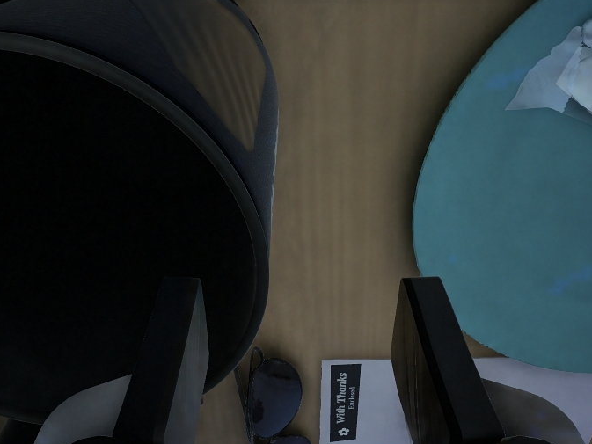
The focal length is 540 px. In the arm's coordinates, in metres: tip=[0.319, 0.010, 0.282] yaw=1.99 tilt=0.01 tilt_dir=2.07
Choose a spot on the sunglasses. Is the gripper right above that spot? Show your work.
Sunglasses: at (269, 399)
Where the gripper would land: (291, 68)
Gap right in the image ≈ -0.015 m
Gap up in the image ≈ -0.216 m
Image right, in the arm's axes = (cos(yaw), sin(yaw)) = (cos(1.99), sin(1.99)) = (-0.407, 0.913)
Image up, in the arm's axes = (-sin(yaw), cos(yaw)) = (-0.913, -0.407)
Move = gap right * image right + gap up * image up = -0.015 * (-0.407, 0.913) + (-0.216) * (-0.913, -0.407) = (0.203, 0.074) m
Target = tip + move = (0.319, 0.010) + (0.203, 0.074) = (0.522, 0.084) m
Distance to move = sqrt(0.203^2 + 0.074^2) = 0.216 m
Lined up (within 0.02 m)? 0.216 >= 0.02, so no
